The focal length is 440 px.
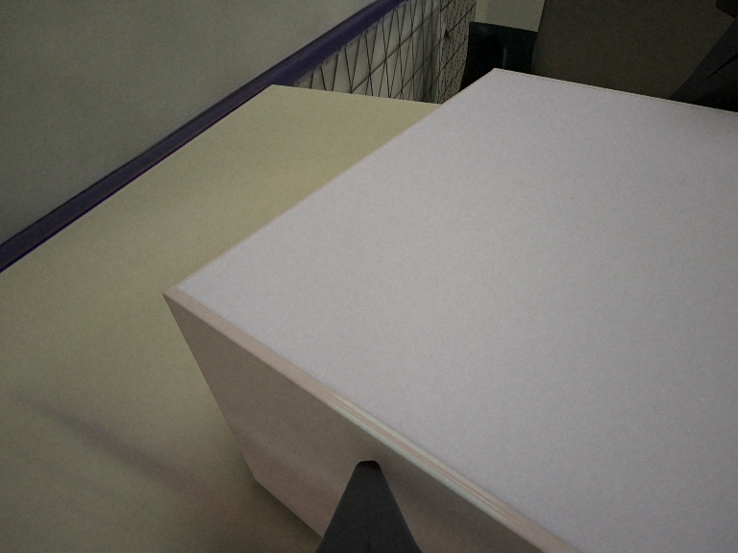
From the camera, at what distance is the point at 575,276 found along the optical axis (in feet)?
0.414

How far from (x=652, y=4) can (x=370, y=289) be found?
1.342 metres

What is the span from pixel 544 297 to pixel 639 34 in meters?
1.314

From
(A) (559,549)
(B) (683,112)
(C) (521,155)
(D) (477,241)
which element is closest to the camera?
(A) (559,549)

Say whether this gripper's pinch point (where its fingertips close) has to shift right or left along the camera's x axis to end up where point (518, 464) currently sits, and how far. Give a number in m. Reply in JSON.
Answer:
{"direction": "right", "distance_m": 0.030}

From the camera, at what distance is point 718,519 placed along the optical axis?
7.9cm

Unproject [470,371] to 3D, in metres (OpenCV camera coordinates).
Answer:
(0.024, 0.022, 0.104)

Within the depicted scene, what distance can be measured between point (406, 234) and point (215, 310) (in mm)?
63

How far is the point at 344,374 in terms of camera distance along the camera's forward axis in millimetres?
104

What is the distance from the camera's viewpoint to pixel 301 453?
135mm

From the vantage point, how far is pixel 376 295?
0.123m

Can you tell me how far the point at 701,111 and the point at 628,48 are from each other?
115.7cm

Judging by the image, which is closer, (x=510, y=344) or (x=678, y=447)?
(x=678, y=447)

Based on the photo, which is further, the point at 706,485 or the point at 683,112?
the point at 683,112

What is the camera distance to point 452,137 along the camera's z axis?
0.193 metres

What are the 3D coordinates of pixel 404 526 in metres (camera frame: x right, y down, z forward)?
(0.006, 0.041, 0.072)

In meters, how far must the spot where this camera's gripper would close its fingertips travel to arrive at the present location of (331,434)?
0.014

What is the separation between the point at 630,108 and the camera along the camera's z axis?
0.687ft

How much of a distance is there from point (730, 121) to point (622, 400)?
0.576 feet

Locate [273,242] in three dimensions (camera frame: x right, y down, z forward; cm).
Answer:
(-3.1, -1.1, 14.2)

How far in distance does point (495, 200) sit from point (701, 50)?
1.318 meters

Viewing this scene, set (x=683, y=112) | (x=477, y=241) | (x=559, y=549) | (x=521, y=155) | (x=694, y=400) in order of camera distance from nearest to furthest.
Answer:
1. (x=559, y=549)
2. (x=694, y=400)
3. (x=477, y=241)
4. (x=521, y=155)
5. (x=683, y=112)

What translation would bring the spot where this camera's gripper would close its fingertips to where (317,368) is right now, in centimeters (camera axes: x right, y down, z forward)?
(-1.2, -2.6, 0.3)

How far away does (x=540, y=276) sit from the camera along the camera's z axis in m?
0.127

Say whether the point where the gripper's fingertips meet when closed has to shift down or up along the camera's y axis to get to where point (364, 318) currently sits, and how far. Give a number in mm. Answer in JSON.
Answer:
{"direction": "up", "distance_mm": 37}

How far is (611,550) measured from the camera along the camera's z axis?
0.249 feet

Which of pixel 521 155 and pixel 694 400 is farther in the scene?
pixel 521 155
